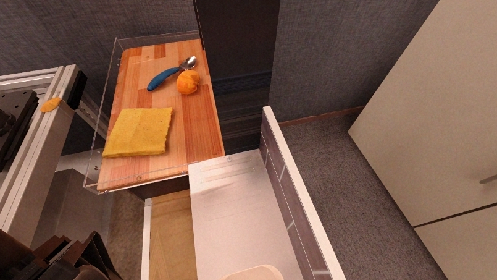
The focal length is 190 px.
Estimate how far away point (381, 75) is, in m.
0.889
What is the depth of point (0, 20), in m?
0.437
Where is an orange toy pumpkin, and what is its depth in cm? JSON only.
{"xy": [190, 85], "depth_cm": 40.2}
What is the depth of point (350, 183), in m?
0.848
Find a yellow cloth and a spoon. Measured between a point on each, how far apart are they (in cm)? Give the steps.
Yellow cloth: at (128, 128), depth ≈ 35.7 cm
Spoon: at (189, 62), depth ≈ 47.5 cm
Difference across the image ≈ 18.5 cm
Depth difference = 47.5 - 35.7 = 11.8 cm
Distance = sqrt(difference across the image^2 + depth difference^2) = sqrt(18.5^2 + 11.8^2) = 21.9 cm
